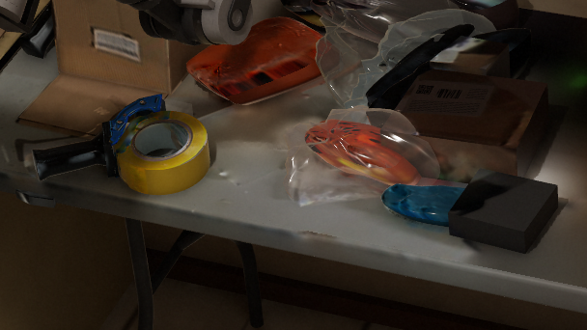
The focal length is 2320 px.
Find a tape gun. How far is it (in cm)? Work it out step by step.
Position in the image: (142, 136)
Opposite edges: (37, 175), (206, 133)
Apparent size = sqrt((206 - 37)^2 + (175 - 133)^2) = 174 px
Actual size: about 25.0 cm
Distance from the camera = focal length * actual size / apparent size = 2320 * 25.0 / 174 = 333.3 cm
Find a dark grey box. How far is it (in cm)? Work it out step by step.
Position in the image: (487, 215)
Opposite edges: (458, 198), (548, 221)
Apparent size = sqrt((548 - 458)^2 + (221 - 198)^2) = 93 px
Actual size: about 12.7 cm
Distance from the camera = focal length * actual size / apparent size = 2320 * 12.7 / 93 = 316.8 cm
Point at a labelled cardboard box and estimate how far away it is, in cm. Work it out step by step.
Position in the image: (492, 117)
Opposite edges: (409, 121), (542, 137)
Apparent size = sqrt((542 - 409)^2 + (137 - 121)^2) = 134 px
Actual size: about 19.8 cm
Distance from the camera = focal length * actual size / apparent size = 2320 * 19.8 / 134 = 342.8 cm
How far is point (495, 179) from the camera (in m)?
3.211
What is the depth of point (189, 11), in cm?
308.2
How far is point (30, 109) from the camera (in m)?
3.514
